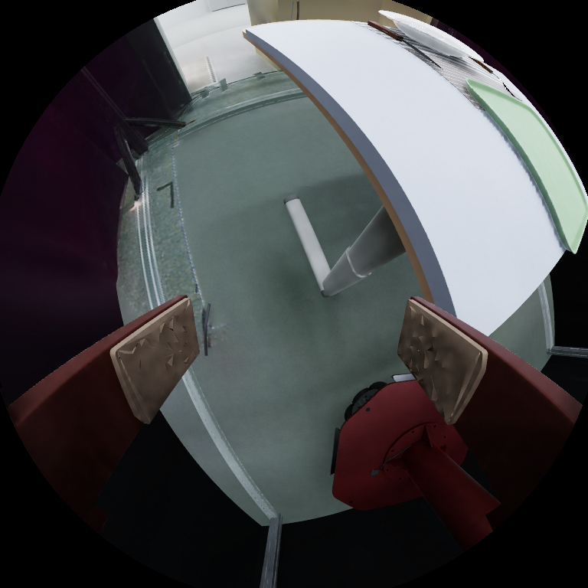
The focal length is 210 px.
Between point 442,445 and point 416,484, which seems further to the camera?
point 442,445

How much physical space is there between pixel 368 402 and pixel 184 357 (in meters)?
0.588

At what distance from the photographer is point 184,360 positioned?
0.062 metres

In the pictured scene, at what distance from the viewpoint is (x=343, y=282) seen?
462 millimetres

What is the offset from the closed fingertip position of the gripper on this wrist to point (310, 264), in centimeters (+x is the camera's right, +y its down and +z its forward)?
(5.8, -11.9, 69.6)

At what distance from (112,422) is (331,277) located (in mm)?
543

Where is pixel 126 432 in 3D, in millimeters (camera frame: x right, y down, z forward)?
(-39, 32, 31)

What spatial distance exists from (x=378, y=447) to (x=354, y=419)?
15.0cm

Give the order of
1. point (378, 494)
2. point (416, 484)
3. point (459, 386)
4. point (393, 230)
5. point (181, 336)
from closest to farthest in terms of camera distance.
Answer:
point (459, 386)
point (181, 336)
point (393, 230)
point (416, 484)
point (378, 494)

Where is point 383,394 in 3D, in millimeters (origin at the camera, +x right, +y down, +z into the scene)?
(253, 283, 518)

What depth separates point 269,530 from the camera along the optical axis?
553 millimetres

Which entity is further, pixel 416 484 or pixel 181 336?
pixel 416 484

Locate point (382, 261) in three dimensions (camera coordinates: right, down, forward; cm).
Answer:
(11.4, -4.2, 25.7)

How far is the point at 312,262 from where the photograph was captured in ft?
2.480

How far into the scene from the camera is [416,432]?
492 millimetres

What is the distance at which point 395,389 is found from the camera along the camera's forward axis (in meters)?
0.518

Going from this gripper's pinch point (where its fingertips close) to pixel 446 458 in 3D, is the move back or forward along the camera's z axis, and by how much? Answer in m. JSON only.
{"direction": "forward", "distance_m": 0.283}

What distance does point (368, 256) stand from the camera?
27.8 centimetres

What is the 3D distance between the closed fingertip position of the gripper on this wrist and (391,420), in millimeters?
637

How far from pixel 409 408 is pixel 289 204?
2.702 ft

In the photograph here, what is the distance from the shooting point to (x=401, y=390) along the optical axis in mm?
517

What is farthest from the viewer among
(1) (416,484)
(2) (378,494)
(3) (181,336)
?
(2) (378,494)

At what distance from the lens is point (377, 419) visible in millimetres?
511

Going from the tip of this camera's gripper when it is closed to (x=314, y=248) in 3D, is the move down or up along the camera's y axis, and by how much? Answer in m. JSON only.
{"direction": "up", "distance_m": 0.177}

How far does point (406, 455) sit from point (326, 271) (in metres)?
0.692

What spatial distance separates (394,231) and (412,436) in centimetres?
65.0
